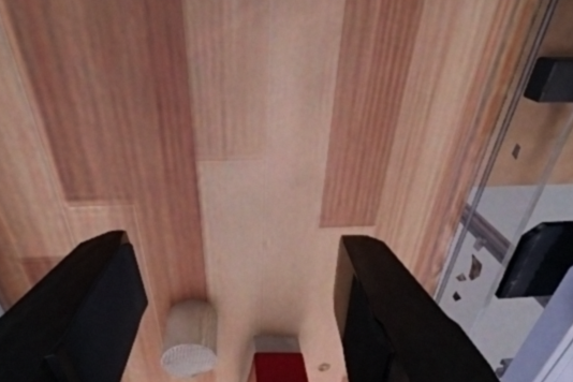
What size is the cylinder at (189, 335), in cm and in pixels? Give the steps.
True size ≈ 4.1 cm
Endpoints: (188, 378), (191, 299)
Size in the image = √((191 - 188)² + (378 - 299)²) = 79 px
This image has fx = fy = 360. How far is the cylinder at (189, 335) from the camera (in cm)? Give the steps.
Distance = focal length × true size / size in the image = 360 × 4.1 / 79 = 18.7 cm
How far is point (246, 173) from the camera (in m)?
0.166
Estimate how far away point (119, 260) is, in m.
0.082
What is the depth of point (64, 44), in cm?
13.1
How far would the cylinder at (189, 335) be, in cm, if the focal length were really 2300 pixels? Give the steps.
Distance = focal length × true size / size in the image = 2300 × 4.1 / 79 = 119.4 cm
